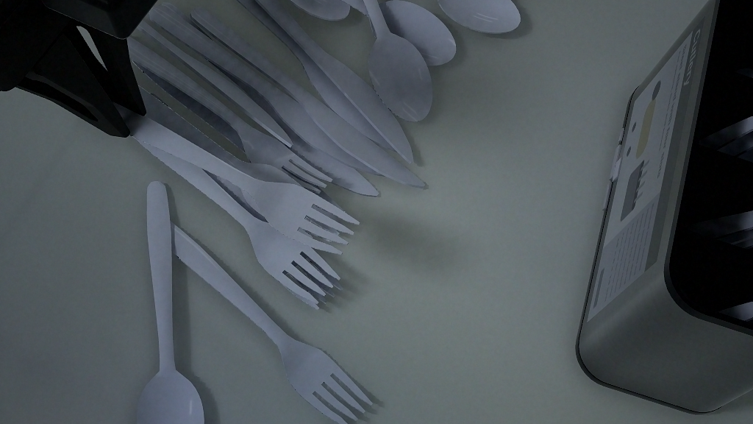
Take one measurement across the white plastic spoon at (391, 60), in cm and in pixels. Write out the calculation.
Physical span ≈ 2.9 cm
Edge pixels: (368, 72), (416, 48)
Span in the image = √((416 − 368)² + (72 − 48)²) = 54 px
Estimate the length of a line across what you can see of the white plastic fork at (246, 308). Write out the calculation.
Physical span ≈ 13.1 cm
Edge pixels: (171, 233), (357, 419)
Span in the image = √((357 − 171)² + (419 − 233)²) = 263 px
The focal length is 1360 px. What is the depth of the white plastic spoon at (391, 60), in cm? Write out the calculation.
Distance = focal length × physical span ÷ span in the image = 1360 × 2.9 ÷ 54 = 73.0 cm
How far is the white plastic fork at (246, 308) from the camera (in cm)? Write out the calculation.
Distance = focal length × physical span ÷ span in the image = 1360 × 13.1 ÷ 263 = 67.7 cm
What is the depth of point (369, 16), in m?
0.73
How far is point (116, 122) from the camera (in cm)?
62.6
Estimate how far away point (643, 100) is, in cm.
71.8
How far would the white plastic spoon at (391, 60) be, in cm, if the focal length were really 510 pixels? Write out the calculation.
Distance = focal length × physical span ÷ span in the image = 510 × 2.9 ÷ 54 = 27.4 cm
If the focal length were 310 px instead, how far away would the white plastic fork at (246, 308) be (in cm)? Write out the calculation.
Distance = focal length × physical span ÷ span in the image = 310 × 13.1 ÷ 263 = 15.4 cm
